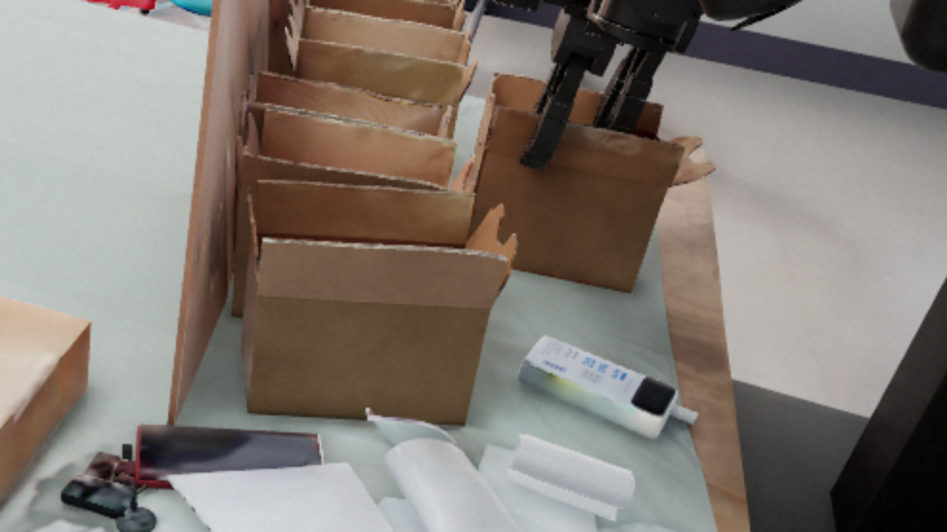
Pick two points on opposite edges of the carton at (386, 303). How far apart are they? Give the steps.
True size ≈ 22.1 cm
Edges: (245, 295), (491, 309)
Size in pixels = √((491 - 245)² + (309 - 295)²) = 246 px
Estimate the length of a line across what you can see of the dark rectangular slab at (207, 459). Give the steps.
True size ≈ 14.6 cm
Edges: (136, 455), (307, 465)
Size in pixels = √((307 - 136)² + (465 - 455)²) = 171 px
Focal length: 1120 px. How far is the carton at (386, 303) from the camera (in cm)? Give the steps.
Distance = focal length · true size / size in pixels = 1120 · 22.1 / 246 = 100.6 cm
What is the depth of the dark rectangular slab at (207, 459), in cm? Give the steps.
Distance = focal length · true size / size in pixels = 1120 · 14.6 / 171 = 95.6 cm
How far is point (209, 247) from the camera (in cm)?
102.3
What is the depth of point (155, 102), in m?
1.592
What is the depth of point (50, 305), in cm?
112.4
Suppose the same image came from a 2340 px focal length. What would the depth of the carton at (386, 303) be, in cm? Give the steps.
Distance = focal length · true size / size in pixels = 2340 · 22.1 / 246 = 210.2 cm
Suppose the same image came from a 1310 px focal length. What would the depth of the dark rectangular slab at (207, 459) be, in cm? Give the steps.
Distance = focal length · true size / size in pixels = 1310 · 14.6 / 171 = 111.8 cm
